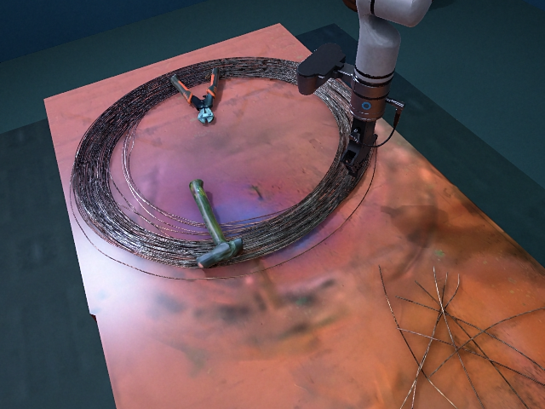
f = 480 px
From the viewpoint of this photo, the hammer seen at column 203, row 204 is 89.5 cm away.
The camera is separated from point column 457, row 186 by 190.4 cm.
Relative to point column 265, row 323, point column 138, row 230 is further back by 15.2 cm.
